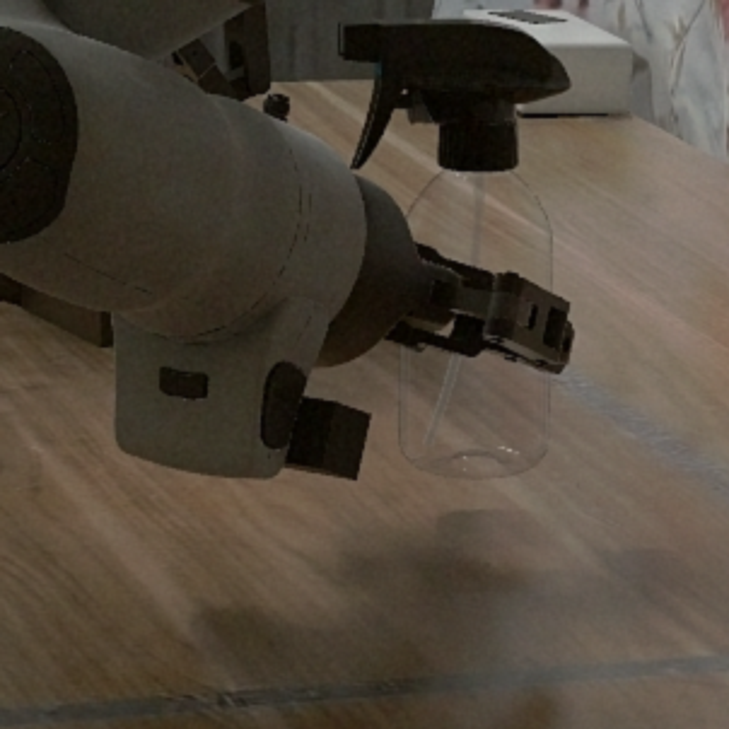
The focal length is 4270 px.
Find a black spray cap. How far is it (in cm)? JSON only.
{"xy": [440, 85], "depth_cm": 166.0}
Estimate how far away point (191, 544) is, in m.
1.667
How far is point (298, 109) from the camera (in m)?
2.630
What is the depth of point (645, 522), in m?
1.724
